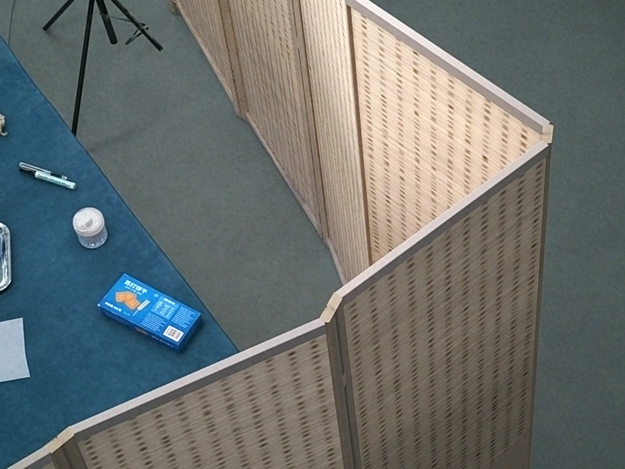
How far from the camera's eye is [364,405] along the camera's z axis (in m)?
3.50

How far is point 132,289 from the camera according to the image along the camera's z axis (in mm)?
4307

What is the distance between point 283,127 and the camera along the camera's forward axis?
16.662 feet

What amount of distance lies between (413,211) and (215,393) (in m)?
0.94

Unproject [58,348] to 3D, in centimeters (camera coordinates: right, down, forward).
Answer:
(-58.0, 26.0, 428.7)

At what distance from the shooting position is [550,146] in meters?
3.26

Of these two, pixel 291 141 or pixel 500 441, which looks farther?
pixel 291 141

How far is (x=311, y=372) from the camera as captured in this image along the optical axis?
321.7cm

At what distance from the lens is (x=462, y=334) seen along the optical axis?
3582mm

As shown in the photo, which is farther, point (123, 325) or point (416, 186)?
point (123, 325)

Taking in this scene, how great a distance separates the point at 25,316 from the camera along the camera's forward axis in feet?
14.23

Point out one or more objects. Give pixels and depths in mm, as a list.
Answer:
- blue cookie box (117,305): 4287 mm
- clear jar (88,242): 4395 mm

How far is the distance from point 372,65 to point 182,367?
98.5cm

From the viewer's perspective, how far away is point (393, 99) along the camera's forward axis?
3.63 meters

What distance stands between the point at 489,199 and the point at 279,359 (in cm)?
46.8

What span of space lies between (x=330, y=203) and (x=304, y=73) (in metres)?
0.48

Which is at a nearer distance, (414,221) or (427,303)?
(427,303)

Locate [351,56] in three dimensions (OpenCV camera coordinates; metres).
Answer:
(0.075, -0.343, 3.619)
